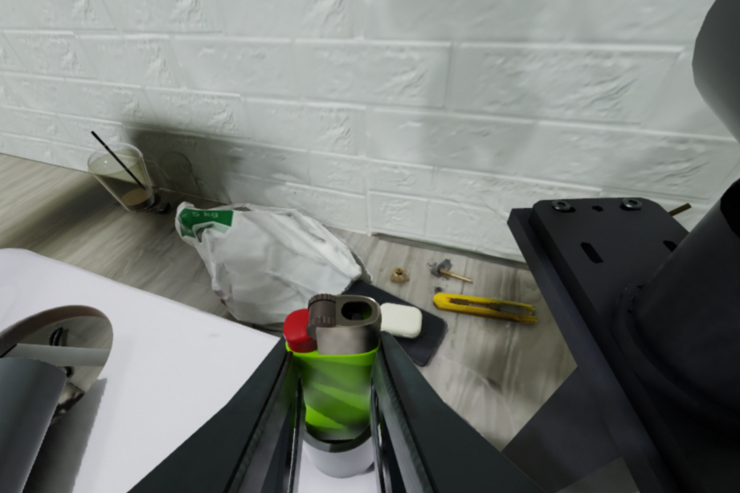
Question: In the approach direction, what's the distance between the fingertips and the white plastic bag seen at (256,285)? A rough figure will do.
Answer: About 12 inches

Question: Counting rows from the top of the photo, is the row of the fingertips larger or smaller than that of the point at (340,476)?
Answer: Smaller

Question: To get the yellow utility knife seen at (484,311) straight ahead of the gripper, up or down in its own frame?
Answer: Down

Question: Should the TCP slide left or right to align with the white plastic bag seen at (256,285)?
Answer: Left

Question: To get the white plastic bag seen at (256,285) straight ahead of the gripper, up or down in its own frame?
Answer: Down

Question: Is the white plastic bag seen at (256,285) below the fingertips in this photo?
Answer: No

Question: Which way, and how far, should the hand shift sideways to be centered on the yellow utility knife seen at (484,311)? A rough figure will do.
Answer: Right 8 inches

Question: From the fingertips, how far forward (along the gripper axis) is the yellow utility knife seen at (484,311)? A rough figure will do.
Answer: About 11 inches

